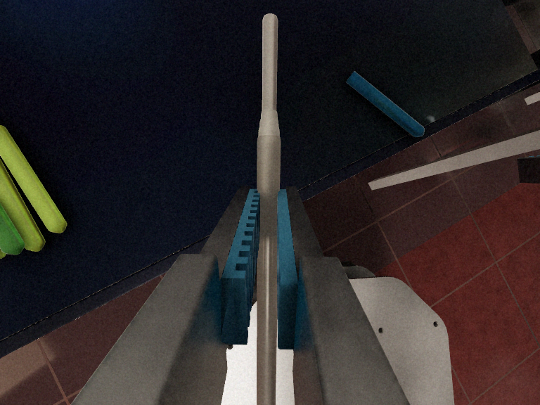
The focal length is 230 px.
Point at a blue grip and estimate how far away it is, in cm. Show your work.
Position in the image: (358, 80)
Endpoints: (350, 76), (423, 135)
Span in the image = sqrt((423 - 350)^2 + (135 - 76)^2) = 94 px
True span ≈ 9.3 cm
Depth = focal length * true span / span in the image = 230 * 9.3 / 94 = 22.8 cm
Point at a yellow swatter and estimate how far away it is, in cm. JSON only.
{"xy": [8, 143], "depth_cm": 18.0}
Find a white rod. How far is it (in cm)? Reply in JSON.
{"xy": [266, 265], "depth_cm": 8.2}
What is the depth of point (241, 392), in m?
0.473
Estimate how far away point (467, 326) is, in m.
1.006
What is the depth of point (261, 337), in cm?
8.8
